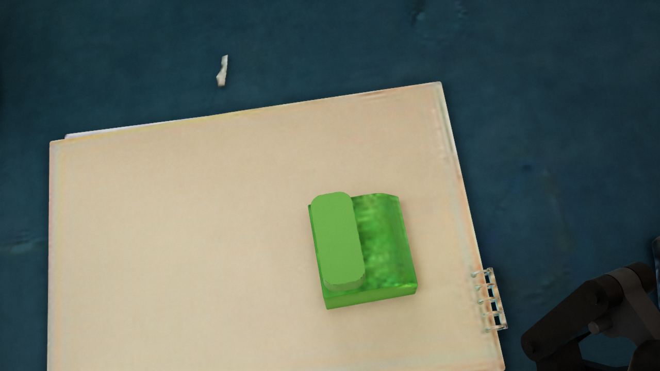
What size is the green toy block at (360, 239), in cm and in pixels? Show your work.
Physical size ≈ 7.0 cm
Edges: (353, 196), (372, 301)
Size in pixels = √((372 - 353)² + (301 - 196)²) = 107 px
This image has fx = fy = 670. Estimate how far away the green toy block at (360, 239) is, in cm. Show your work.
Depth = focal length × physical size / size in pixels = 670 × 7.0 / 107 = 43.8 cm
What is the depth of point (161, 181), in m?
0.485
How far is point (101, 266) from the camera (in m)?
0.463
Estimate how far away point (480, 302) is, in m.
0.442
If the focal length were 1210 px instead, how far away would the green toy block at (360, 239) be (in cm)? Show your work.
Depth = focal length × physical size / size in pixels = 1210 × 7.0 / 107 = 79.2 cm
